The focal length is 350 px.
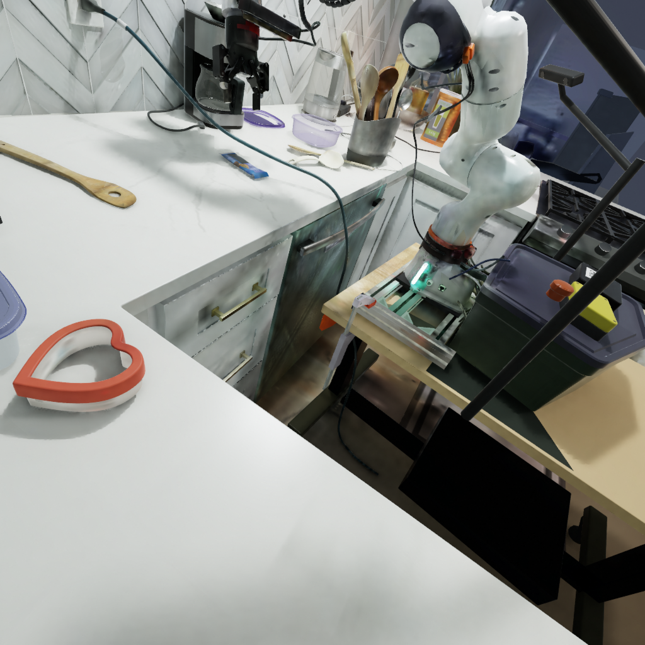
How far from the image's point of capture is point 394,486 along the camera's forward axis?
1.359m

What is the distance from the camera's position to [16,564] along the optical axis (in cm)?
25.7

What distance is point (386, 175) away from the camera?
1.181m

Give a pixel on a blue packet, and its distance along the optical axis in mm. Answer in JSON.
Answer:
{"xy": [256, 172], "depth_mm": 871}

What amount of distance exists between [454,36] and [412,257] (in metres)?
0.706

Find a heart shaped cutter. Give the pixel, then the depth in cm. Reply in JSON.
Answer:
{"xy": [39, 393], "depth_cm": 31.9}

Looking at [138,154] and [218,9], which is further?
[218,9]

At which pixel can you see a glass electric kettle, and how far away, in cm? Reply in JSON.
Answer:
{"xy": [326, 99], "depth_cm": 138.4}

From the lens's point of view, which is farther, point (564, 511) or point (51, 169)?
point (564, 511)

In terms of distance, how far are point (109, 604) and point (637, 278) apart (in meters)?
1.589

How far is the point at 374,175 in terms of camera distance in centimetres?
114.6

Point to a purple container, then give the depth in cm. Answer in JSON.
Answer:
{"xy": [313, 126], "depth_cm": 129.4}

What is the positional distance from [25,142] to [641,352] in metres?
1.912

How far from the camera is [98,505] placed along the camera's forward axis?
297 mm

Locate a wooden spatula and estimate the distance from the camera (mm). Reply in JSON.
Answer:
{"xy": [96, 187], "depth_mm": 636}

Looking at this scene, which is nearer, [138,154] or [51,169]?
[51,169]

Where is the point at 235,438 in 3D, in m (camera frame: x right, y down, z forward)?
(-0.093, 0.125, 0.372)

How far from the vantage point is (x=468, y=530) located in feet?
3.535

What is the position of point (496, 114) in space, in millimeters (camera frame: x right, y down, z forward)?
(330, -394, 657)

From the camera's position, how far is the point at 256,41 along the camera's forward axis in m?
0.780

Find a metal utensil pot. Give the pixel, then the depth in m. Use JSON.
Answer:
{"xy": [361, 150], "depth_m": 1.138}

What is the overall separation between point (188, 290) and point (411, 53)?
0.557m

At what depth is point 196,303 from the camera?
63.1cm
